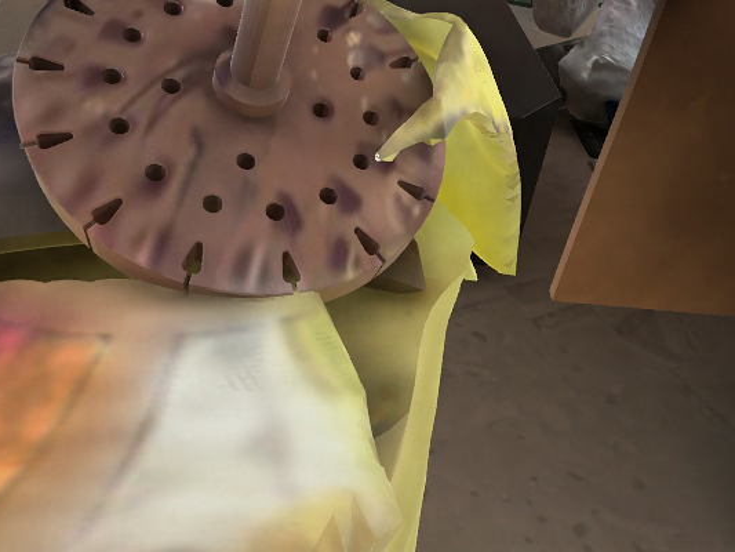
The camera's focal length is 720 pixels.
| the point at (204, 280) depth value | 18.2 cm |
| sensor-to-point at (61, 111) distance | 19.2 cm |
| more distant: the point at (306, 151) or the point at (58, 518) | The point at (306, 151) |
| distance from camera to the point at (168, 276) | 17.9 cm |
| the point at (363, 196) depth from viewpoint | 20.9 cm |
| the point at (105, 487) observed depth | 12.1 cm |
